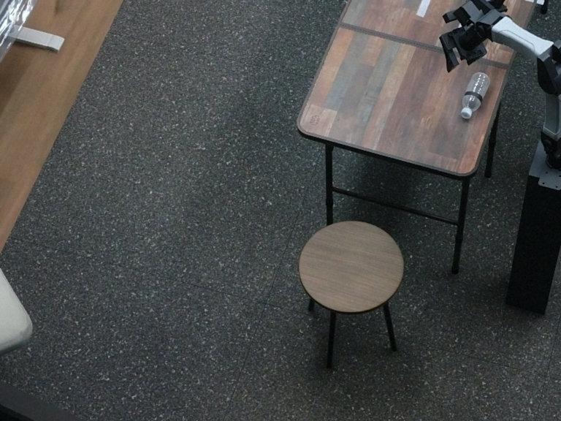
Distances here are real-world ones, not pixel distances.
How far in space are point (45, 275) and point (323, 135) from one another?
1.24 meters

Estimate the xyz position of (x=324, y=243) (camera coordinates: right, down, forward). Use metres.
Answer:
(0.144, 0.106, 4.513)

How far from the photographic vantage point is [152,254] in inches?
198.43

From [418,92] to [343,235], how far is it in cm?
52.4

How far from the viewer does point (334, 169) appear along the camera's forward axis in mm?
5194

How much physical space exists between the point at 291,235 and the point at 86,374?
2.925 ft

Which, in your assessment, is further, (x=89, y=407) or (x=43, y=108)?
(x=43, y=108)

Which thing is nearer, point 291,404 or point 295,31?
point 291,404

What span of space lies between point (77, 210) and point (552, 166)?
6.115ft

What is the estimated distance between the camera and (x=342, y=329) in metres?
4.84

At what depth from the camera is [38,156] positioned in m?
5.30

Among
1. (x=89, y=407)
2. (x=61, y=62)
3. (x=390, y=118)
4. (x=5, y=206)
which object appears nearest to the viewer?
(x=390, y=118)

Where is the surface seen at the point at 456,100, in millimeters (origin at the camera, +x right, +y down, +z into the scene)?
(568, -354, 4472)

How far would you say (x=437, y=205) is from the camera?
200.29 inches

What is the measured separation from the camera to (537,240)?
4445mm

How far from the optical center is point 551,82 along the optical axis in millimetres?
3847

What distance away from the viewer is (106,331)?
4884mm
